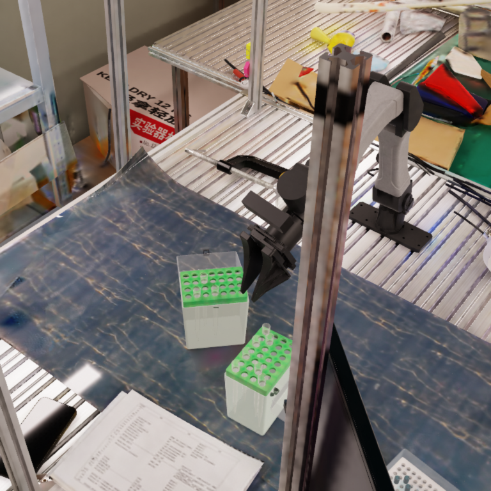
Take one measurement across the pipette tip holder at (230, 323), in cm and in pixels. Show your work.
Physical size ≈ 20.2 cm
Edges: (209, 251), (220, 346)
Size in the image = √((220 − 209)² + (346 − 251)²) = 96 px
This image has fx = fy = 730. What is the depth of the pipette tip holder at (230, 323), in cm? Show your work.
Distance from the camera = focal length × physical size ÷ size in the image = 730 × 20.2 ÷ 96 = 153.6 cm
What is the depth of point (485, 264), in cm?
161.6
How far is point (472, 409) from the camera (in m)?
1.36
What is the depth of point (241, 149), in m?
1.97
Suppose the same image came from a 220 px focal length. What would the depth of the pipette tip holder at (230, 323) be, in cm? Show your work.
Distance from the camera = focal length × physical size ÷ size in the image = 220 × 20.2 ÷ 96 = 46.3 cm
